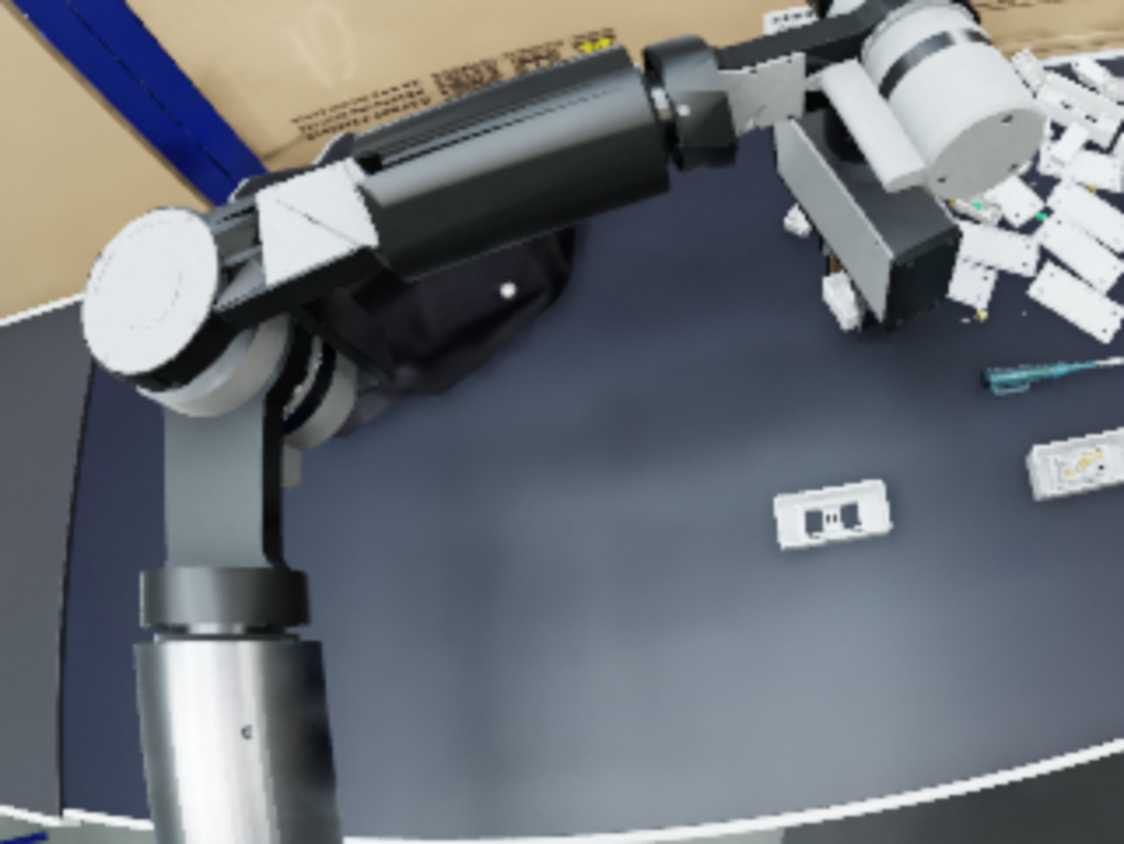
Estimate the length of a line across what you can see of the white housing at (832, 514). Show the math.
Actual span ≈ 7.9 cm
Edge pixels: (778, 524), (885, 506)
Apparent span = √((885 − 778)² + (524 − 506)²) = 109 px
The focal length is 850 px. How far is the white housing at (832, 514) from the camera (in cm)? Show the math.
Depth = focal length × actual span / apparent span = 850 × 7.9 / 109 = 61.6 cm
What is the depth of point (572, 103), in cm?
29.2
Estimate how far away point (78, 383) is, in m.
0.797
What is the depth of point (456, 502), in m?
0.656
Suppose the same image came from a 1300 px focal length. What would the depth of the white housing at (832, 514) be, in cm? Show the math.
Depth = focal length × actual span / apparent span = 1300 × 7.9 / 109 = 94.2 cm
